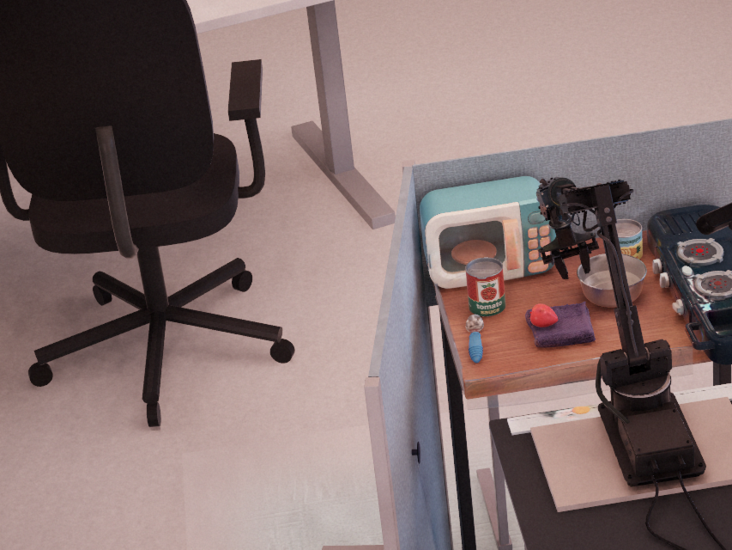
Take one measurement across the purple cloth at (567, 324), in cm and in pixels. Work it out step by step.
Physical span ≈ 10.1 cm
Edges: (531, 329), (590, 321)
Apparent span = √((590 − 531)² + (329 − 321)²) = 60 px
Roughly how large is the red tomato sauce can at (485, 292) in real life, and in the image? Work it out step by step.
Physical span ≈ 10.3 cm
Edges: (483, 257), (488, 316)
Apparent span = √((488 − 483)² + (316 − 257)²) = 59 px
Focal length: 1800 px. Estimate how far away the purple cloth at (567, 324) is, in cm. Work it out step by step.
Distance = focal length × physical span / apparent span = 1800 × 10.1 / 60 = 303.0 cm
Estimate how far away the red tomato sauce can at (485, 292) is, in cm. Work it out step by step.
Distance = focal length × physical span / apparent span = 1800 × 10.3 / 59 = 314.2 cm
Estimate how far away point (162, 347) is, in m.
4.282
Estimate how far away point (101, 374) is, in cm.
439.0
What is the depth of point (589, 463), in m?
2.748
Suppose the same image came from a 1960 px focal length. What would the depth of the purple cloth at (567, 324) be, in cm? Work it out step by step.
Distance = focal length × physical span / apparent span = 1960 × 10.1 / 60 = 329.9 cm
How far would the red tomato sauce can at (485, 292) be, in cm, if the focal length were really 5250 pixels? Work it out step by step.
Distance = focal length × physical span / apparent span = 5250 × 10.3 / 59 = 916.5 cm
